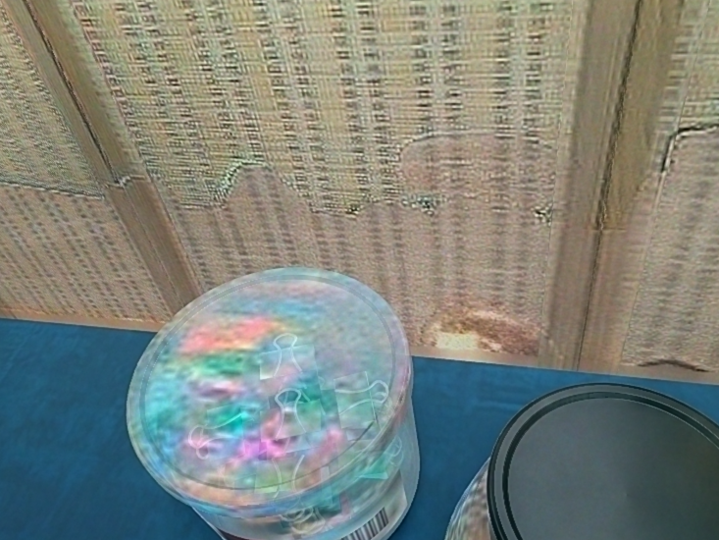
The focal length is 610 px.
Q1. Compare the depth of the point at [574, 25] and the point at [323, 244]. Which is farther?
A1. the point at [323, 244]

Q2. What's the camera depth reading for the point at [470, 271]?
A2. 56.1 cm

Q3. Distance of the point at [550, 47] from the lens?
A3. 39.8 cm

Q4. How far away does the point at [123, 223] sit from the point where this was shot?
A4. 66.0 cm

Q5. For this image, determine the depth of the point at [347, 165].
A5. 51.4 cm

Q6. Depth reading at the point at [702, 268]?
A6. 48.6 cm

